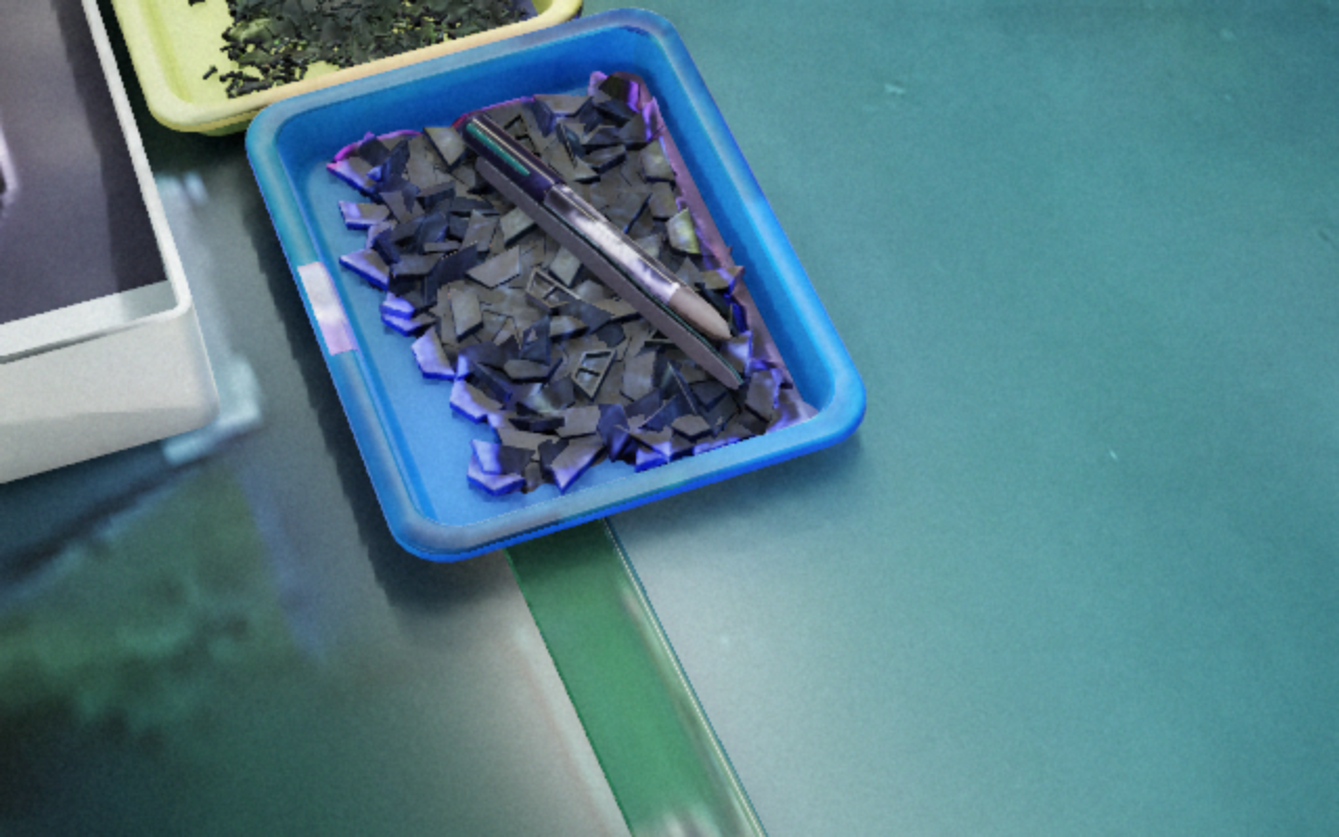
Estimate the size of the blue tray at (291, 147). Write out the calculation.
True size ≈ 17.9 cm
Edge pixels: (326, 360), (763, 193)
Apparent size = √((763 - 326)² + (360 - 193)²) = 468 px
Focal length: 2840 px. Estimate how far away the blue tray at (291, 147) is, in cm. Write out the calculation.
Distance from the camera = focal length · true size / apparent size = 2840 · 17.9 / 468 = 108.6 cm
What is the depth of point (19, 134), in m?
1.116
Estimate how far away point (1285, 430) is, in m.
1.044
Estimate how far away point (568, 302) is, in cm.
107.1
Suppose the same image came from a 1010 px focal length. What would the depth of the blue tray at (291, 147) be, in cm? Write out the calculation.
Distance from the camera = focal length · true size / apparent size = 1010 · 17.9 / 468 = 38.6 cm
